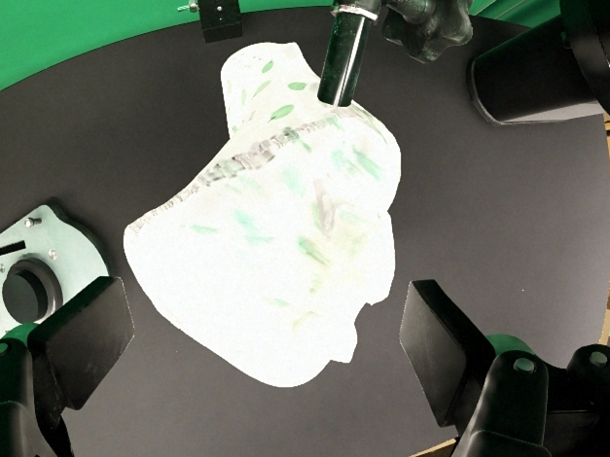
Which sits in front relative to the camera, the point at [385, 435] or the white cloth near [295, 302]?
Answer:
The white cloth near [295, 302], it seems.
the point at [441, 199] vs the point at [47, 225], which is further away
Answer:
The farther one is the point at [441, 199].
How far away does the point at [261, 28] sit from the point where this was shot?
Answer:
Its depth is about 32.6 cm.
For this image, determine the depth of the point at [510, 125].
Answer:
Looks like 39.3 cm.
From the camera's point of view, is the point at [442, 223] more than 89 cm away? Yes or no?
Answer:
No.
